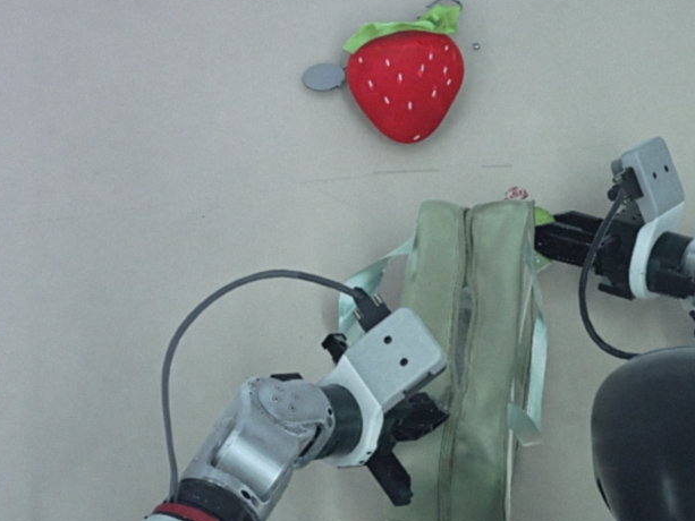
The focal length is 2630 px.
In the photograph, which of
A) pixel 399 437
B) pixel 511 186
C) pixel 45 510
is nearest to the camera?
pixel 399 437

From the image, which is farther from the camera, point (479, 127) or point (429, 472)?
point (479, 127)

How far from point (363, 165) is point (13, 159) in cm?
28.6

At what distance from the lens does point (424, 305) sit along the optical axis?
190.2 centimetres

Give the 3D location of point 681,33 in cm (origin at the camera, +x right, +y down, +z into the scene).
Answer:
(28.4, -19.3, 223.2)

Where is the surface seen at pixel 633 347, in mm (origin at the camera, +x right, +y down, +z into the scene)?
(223, 68, 2053)

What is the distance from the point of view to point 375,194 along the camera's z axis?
2131 mm

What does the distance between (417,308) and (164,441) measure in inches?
9.28

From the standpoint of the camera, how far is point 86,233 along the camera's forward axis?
6.899 ft

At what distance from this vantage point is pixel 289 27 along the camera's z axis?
2227 millimetres

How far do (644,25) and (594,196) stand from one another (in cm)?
18.8

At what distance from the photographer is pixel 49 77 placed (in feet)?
7.191

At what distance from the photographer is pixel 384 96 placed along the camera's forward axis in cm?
213.6

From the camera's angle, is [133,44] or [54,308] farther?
[133,44]

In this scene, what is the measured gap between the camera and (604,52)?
7.280ft

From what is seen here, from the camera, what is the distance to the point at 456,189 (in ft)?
7.004

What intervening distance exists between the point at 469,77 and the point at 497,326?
0.376 meters
